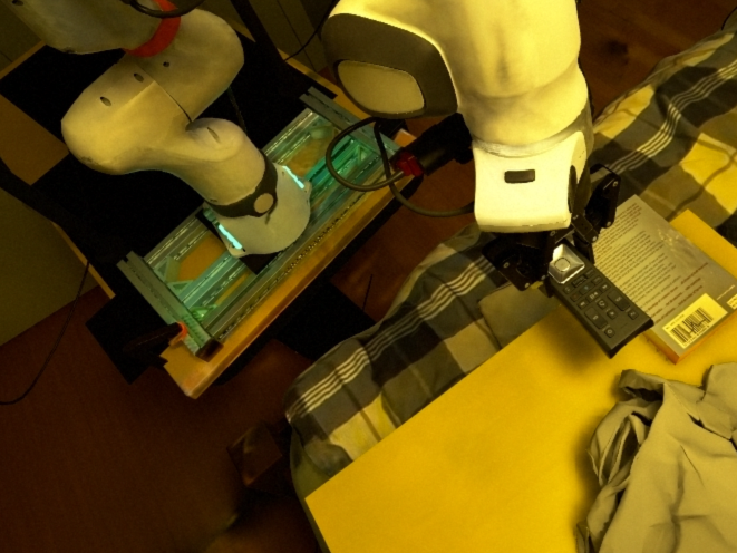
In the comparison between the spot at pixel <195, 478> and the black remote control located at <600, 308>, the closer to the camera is the black remote control located at <600, 308>.
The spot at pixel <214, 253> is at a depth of 44.6 inches.
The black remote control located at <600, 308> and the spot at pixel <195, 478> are 65.3 inches apart.
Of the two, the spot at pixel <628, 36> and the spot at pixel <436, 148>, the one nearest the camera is the spot at pixel <436, 148>.
